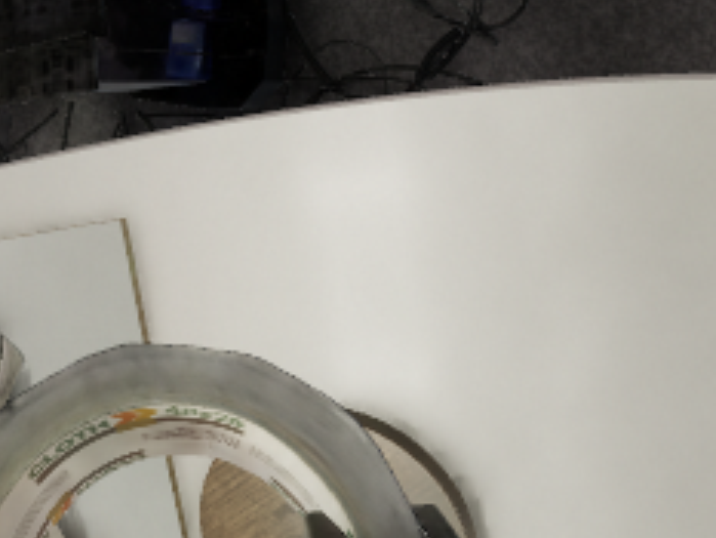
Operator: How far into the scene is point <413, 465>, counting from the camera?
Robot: 37.7 cm.
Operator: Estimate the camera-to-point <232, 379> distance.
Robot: About 15.0 cm from the camera.
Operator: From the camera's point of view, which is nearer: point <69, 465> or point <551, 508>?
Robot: Point <69, 465>, it seems.
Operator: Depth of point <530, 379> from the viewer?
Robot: Maybe 36.3 cm.
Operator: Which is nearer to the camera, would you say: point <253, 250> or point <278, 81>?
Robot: It's point <253, 250>.
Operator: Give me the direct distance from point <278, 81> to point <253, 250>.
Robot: My estimate is 81.4 cm.
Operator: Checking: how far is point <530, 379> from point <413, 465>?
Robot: I get 7.3 cm.
